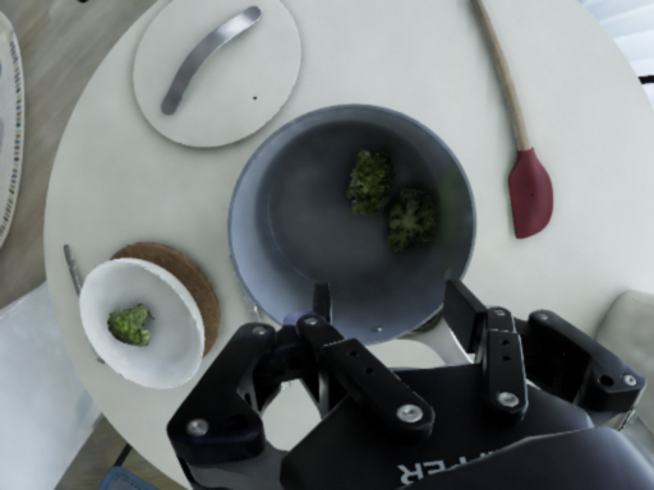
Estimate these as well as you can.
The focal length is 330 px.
**Question:** Along the viewing direction, how far away is the red spatula @ column 526, row 175 (cm)? Number only.
**Answer:** 34.5

**Question:** How far is the small broccoli floret @ column 127, row 322 from where the picture was taken (cm)? Number only.
**Answer:** 34.1

**Question:** Order the spot at column 114, row 354 and the spot at column 281, row 332 by distance to the camera: which is closest?
**Answer:** spot at column 281, row 332

**Question:** What's the camera depth reading for the white bowl @ column 152, row 364 (cm)? Number only.
**Answer:** 39.2

